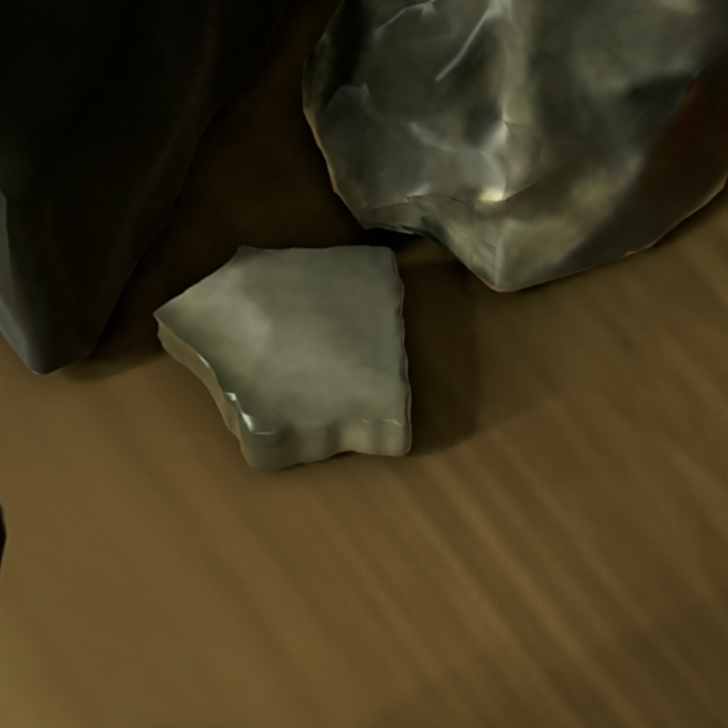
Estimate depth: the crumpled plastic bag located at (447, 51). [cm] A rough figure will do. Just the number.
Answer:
39
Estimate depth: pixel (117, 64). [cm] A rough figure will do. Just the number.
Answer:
35
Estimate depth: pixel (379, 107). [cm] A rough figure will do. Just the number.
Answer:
39
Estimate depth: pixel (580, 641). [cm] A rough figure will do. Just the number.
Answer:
38
